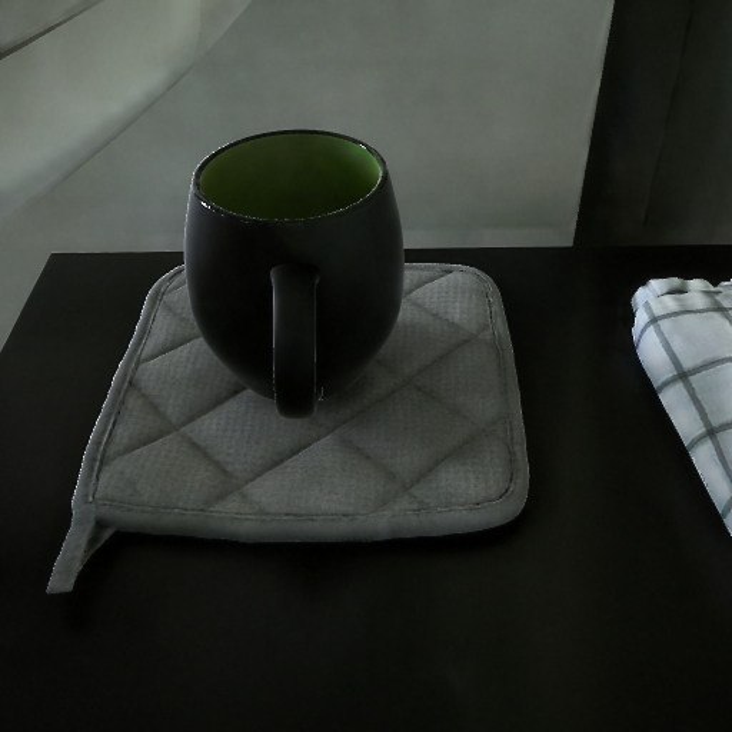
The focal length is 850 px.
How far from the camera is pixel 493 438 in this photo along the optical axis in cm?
40.1

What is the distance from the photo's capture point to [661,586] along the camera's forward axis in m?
0.348

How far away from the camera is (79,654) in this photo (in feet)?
1.071

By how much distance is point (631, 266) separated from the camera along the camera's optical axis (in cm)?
52.9

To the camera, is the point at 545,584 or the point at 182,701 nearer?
the point at 182,701

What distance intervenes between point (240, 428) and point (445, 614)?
0.441 ft

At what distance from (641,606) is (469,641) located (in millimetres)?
72

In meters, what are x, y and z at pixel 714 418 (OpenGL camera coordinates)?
(0.163, -0.024, -0.399)

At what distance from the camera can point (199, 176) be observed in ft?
1.234

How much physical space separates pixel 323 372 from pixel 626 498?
149 mm

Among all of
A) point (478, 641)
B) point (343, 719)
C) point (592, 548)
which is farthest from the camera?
point (592, 548)

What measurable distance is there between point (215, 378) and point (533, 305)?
19.1cm

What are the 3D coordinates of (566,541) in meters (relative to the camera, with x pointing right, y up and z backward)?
(0.087, -0.075, -0.366)

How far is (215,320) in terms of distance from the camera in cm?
38.0

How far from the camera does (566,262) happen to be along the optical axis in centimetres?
53.4

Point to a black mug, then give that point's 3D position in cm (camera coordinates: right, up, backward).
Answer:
(252,239), at (-4.7, 5.2, -34.9)

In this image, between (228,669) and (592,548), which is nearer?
(228,669)

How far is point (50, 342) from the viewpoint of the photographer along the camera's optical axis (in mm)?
476
